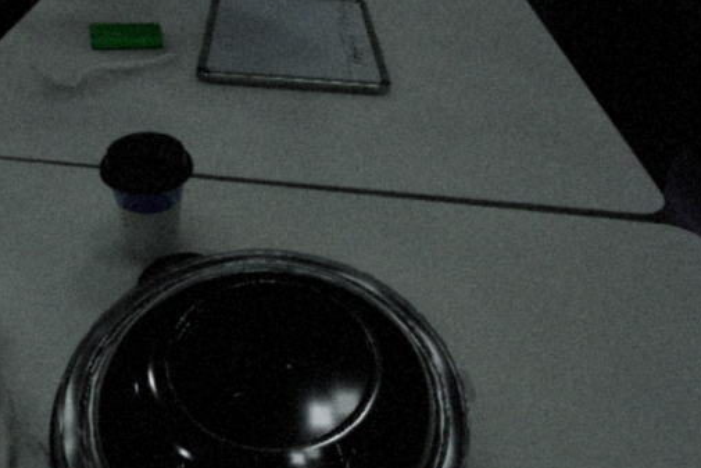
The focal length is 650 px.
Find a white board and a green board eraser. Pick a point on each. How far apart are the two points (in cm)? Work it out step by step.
White board: pixel (254, 34), depth ≈ 105.4 cm
Green board eraser: pixel (143, 36), depth ≈ 97.8 cm
Offset in the image plane ≈ 15.9 cm
Depth offset = 105.4 − 97.8 = 7.6 cm
Total distance = √(offset in the image plane² + depth offset²) = √(15.9² + 7.6²) = 17.6 cm
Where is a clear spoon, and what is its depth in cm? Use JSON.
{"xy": [53, 78], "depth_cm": 87.1}
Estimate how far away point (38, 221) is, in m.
0.65
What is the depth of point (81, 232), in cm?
64.7
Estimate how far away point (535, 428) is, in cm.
52.1
